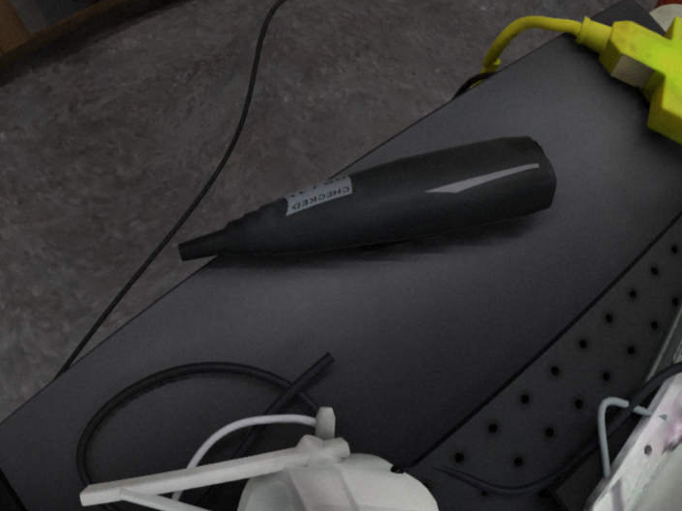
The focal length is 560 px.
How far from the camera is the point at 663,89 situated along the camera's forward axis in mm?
341

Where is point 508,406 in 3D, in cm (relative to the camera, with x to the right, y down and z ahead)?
(9.5, 8.4, 29.9)

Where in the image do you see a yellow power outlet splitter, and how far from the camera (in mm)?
(671,105), 333 mm

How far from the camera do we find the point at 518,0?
1327 mm

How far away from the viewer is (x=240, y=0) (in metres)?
1.24

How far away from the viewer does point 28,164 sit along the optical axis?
109.8 cm

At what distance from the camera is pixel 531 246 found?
338mm

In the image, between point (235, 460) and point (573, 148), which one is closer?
point (235, 460)

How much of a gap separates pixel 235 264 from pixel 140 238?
2.746 ft

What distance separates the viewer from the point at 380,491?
19.7 cm

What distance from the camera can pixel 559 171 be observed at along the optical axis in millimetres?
354

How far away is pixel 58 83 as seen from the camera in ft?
3.78

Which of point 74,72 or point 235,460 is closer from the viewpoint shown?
point 235,460

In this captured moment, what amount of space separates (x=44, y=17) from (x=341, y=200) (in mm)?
1035

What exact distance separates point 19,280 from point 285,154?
61.2 centimetres

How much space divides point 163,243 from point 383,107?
90.2cm

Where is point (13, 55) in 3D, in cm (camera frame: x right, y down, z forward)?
(-77.2, -49.4, 113.8)

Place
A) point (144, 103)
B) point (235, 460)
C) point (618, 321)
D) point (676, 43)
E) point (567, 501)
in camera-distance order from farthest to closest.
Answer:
point (144, 103)
point (676, 43)
point (618, 321)
point (567, 501)
point (235, 460)
